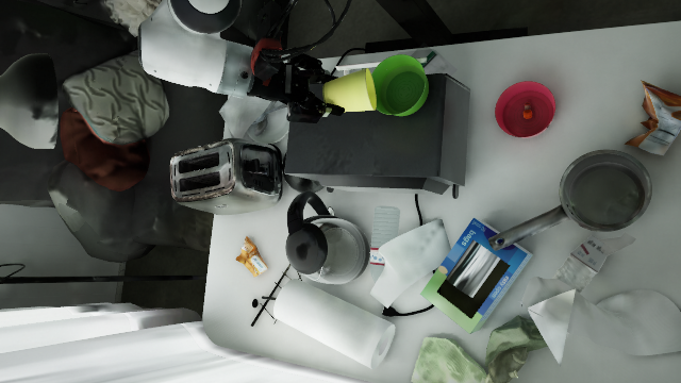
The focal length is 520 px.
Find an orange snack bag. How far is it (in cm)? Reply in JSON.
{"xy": [664, 113], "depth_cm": 93.6}
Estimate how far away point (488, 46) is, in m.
1.173
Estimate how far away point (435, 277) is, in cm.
107.6
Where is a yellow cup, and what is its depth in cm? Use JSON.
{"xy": [354, 94], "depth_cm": 90.5}
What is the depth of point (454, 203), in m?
1.162
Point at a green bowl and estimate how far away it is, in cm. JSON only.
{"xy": [394, 79], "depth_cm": 104.5}
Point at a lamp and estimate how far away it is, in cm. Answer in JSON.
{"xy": [34, 114], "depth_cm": 97.2}
